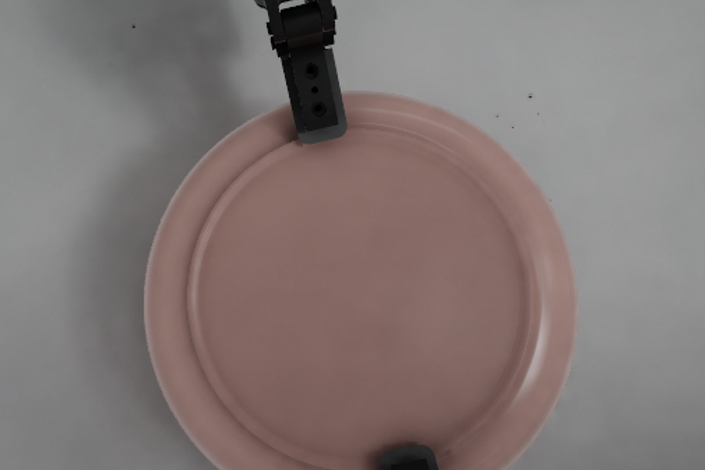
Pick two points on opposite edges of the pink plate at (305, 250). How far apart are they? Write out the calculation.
Physical size: about 18.7 cm
Opposite edges: (152, 362), (569, 250)
Size in the image = sqrt((569 - 152)^2 + (362 - 250)^2) = 432 px
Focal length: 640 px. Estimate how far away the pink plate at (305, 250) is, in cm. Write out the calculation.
Depth = focal length * physical size / size in the image = 640 * 18.7 / 432 = 27.7 cm
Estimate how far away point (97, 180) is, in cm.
40.4
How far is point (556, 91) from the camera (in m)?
0.39
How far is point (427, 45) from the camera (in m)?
0.40
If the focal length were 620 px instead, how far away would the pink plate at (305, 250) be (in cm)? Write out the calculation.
Depth = focal length * physical size / size in the image = 620 * 18.7 / 432 = 26.8 cm
